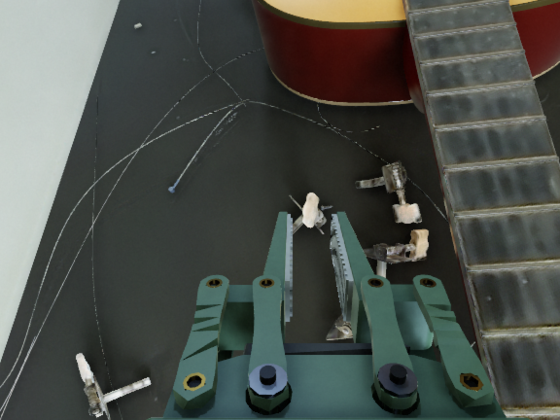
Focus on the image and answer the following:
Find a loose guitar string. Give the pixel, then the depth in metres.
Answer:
(171, 190), 0.311 metres

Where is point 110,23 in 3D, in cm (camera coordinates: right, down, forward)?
(-17.7, -19.4, 39.8)

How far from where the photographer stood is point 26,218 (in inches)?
12.10

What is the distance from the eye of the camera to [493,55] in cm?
20.1

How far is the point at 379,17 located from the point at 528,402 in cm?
21.6

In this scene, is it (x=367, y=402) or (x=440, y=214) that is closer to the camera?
(x=367, y=402)

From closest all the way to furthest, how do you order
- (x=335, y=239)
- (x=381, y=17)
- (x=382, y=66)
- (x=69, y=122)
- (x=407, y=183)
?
1. (x=335, y=239)
2. (x=381, y=17)
3. (x=382, y=66)
4. (x=407, y=183)
5. (x=69, y=122)

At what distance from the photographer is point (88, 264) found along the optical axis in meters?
0.30

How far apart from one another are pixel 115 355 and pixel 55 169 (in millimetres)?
170

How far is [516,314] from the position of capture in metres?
0.15

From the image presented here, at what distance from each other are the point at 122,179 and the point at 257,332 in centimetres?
25.3

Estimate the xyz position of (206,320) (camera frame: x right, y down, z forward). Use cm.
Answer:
(-2.4, 3.7, 12.6)

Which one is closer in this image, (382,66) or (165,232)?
(382,66)

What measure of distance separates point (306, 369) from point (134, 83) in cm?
33.9

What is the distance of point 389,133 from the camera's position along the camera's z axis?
0.30m

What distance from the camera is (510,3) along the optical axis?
21.9 centimetres

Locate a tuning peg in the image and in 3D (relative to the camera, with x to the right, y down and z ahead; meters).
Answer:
(308, 218), at (0.019, 0.005, 0.245)

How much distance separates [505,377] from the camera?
5.83 inches

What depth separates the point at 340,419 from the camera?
3.40 inches
